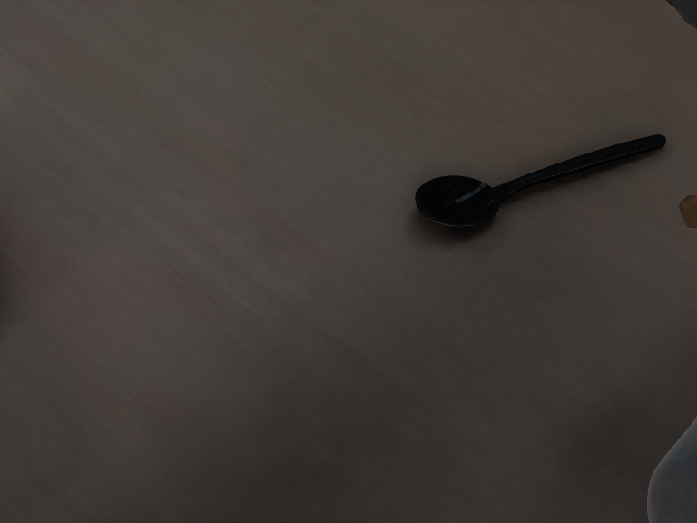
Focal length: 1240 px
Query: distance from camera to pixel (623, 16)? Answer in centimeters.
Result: 60.6 centimeters
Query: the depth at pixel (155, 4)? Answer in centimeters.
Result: 63.8 centimeters
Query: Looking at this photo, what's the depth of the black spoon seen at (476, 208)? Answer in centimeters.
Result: 54.6 centimeters
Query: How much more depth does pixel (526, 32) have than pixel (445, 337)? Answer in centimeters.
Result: 9.3 centimeters
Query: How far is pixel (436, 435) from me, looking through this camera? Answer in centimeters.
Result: 48.8 centimeters
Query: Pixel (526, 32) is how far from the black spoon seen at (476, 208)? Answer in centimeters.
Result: 11.1 centimeters
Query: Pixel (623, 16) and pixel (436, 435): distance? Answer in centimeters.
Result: 24.3 centimeters
